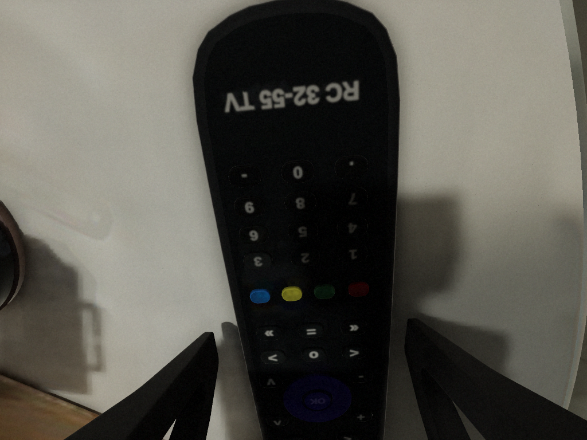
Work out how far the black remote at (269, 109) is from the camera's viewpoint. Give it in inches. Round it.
Roughly 3 inches from the viewpoint.
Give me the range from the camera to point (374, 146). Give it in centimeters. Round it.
Close to 7 centimeters.
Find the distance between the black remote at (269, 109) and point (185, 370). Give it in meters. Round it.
Just about 0.07 meters.
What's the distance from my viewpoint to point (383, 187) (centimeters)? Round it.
Roughly 8 centimeters.
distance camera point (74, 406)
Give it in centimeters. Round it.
Roughly 14 centimeters from the viewpoint.
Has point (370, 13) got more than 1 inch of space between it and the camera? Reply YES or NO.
YES
